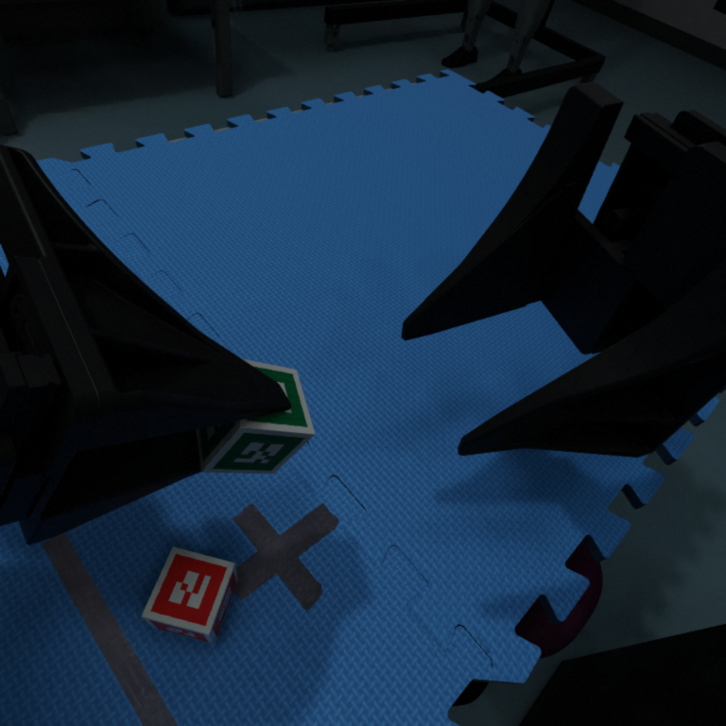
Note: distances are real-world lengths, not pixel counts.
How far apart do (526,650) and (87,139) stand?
160.0 cm

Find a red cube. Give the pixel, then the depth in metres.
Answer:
(183, 596), 0.226 metres

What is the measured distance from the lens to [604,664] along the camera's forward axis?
1.973ft

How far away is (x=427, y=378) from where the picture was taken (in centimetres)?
37.1

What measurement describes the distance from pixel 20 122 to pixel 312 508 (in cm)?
160.1

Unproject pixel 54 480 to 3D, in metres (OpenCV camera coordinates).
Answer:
(-0.083, 0.032, 0.127)

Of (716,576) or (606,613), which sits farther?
(716,576)

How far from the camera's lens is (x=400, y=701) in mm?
241

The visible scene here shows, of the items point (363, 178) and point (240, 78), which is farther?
point (240, 78)

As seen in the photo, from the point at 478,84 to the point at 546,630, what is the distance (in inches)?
70.79

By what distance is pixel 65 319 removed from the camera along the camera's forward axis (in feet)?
0.392

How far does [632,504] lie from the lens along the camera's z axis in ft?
1.121

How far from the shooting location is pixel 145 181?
46.7 cm

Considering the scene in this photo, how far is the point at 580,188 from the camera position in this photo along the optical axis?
0.194 m

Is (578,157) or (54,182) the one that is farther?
(54,182)

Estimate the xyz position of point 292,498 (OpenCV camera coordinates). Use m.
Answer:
(-0.044, 0.085, 0.296)

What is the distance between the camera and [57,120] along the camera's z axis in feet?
4.510

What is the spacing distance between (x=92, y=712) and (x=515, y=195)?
0.302 m
